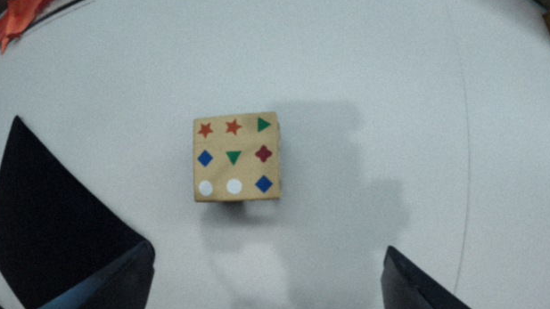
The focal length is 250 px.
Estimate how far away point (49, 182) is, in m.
0.21
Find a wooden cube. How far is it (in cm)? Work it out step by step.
Position in the image: (230, 167)
Edges: (235, 114), (238, 202)
Span in the image = √((238 − 235)² + (202 − 114)²) = 88 px
Actual span ≈ 5.8 cm
Depth = focal length × actual span ÷ span in the image = 250 × 5.8 ÷ 88 = 16.5 cm
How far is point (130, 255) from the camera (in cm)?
7.2
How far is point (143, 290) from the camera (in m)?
0.07
